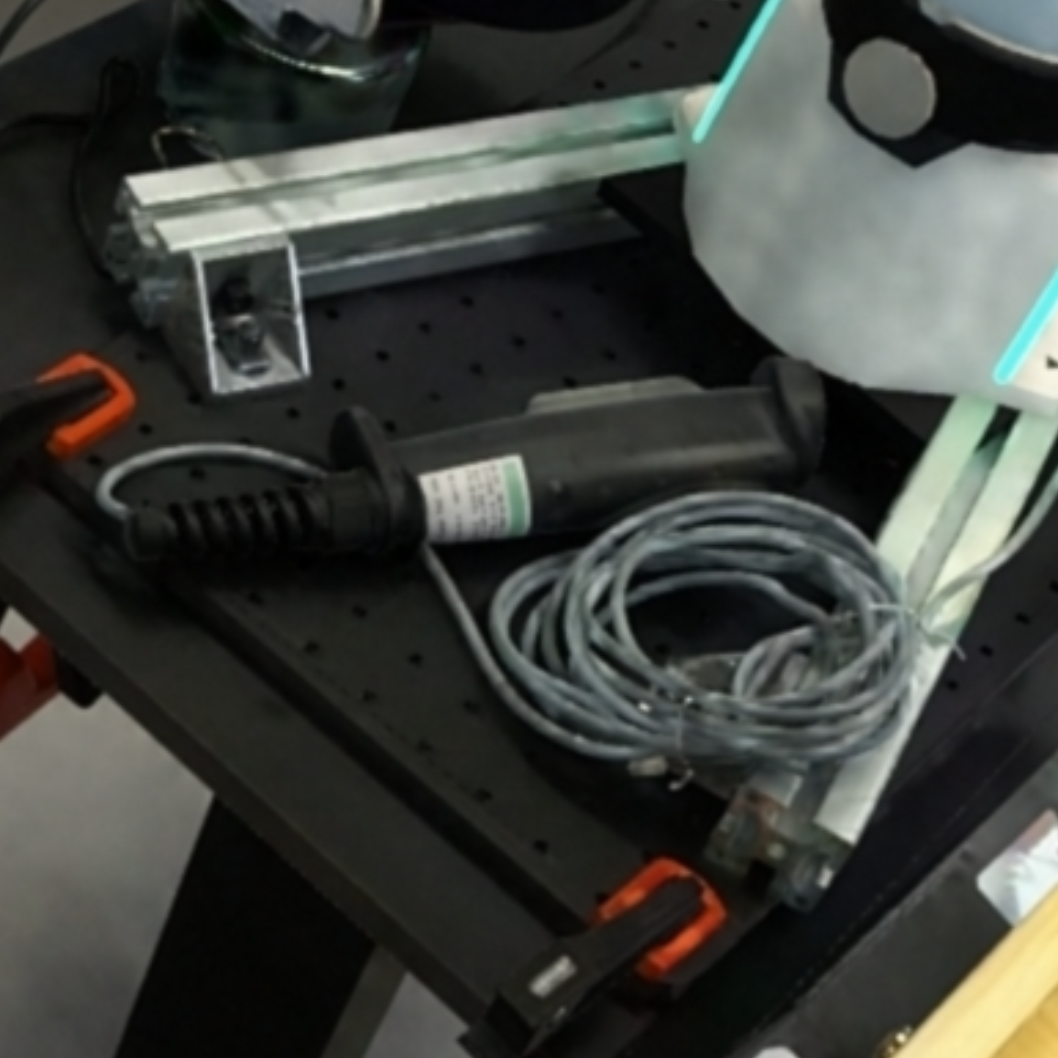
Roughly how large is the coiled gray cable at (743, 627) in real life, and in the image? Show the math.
Actual size: about 13.8 cm
Edge pixels: (489, 627), (915, 627)
Size in pixels = 915 - 489 = 426 px
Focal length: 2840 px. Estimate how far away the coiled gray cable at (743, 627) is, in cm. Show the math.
Distance = focal length * actual size / size in pixels = 2840 * 13.8 / 426 = 92.0 cm
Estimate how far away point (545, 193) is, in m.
1.053
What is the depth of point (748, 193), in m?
1.023
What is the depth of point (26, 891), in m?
1.716
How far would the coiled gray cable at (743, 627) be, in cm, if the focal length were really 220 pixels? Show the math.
Distance = focal length * actual size / size in pixels = 220 * 13.8 / 426 = 7.1 cm
